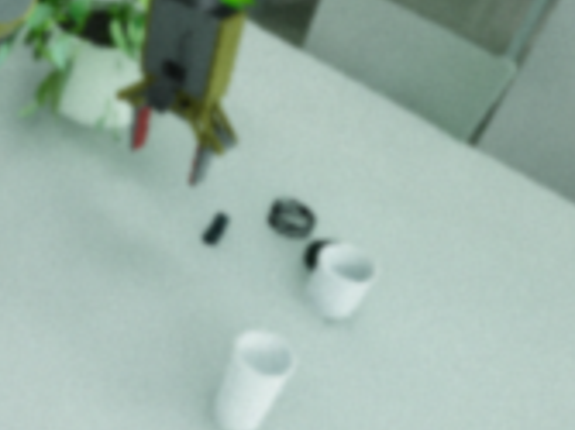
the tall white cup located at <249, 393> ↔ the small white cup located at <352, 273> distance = 0.28 metres
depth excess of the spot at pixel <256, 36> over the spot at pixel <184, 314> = 0.71 metres
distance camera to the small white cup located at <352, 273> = 0.87 metres
